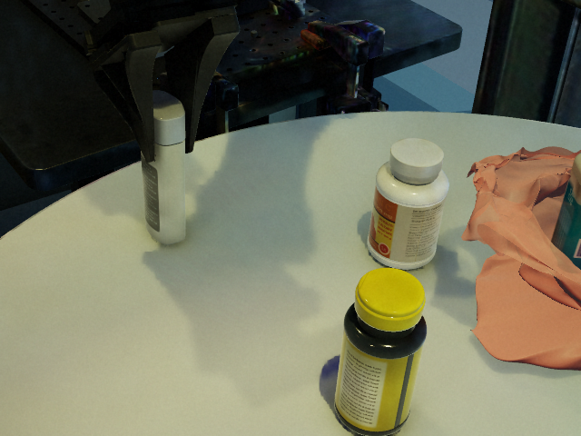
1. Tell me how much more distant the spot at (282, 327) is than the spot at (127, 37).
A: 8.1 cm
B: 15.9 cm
A
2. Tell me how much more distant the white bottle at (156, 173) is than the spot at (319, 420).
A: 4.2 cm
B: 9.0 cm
B
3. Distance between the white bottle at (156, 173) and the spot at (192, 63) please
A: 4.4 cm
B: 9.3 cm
B
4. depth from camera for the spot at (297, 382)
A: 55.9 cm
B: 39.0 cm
A
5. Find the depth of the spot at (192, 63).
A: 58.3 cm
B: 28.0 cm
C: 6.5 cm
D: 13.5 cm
A
